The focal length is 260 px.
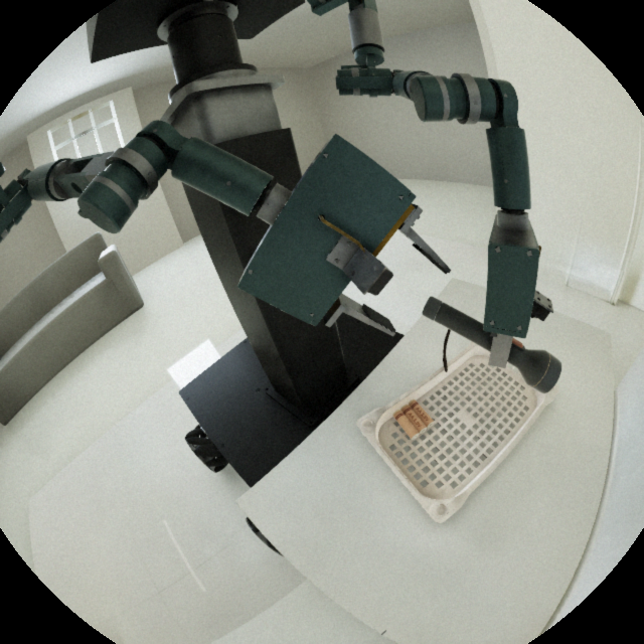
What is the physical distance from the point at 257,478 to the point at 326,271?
458 mm

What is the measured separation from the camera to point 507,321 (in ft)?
0.627

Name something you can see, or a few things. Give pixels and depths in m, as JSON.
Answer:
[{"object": "black flashlight", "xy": [542, 375], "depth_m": 0.231}, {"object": "white tray", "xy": [382, 431], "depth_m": 0.352}]

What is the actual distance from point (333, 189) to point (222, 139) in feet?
0.616

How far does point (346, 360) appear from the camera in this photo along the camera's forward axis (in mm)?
679

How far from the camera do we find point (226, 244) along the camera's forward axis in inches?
13.19

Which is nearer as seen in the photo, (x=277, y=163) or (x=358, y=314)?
(x=358, y=314)

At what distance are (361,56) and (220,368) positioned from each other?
87.5 centimetres

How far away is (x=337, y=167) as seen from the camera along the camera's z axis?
0.570 ft

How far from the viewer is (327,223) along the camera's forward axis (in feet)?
0.612

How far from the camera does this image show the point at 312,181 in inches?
7.03

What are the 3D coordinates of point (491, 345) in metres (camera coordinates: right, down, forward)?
(0.206, 0.029, 0.274)

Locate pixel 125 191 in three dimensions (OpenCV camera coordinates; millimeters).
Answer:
(-139, -92, 133)

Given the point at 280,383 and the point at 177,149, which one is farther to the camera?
the point at 280,383

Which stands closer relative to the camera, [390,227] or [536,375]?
[390,227]

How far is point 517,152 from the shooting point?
0.152 metres

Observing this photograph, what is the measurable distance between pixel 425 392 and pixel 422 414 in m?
0.048

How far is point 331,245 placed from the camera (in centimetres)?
20.8
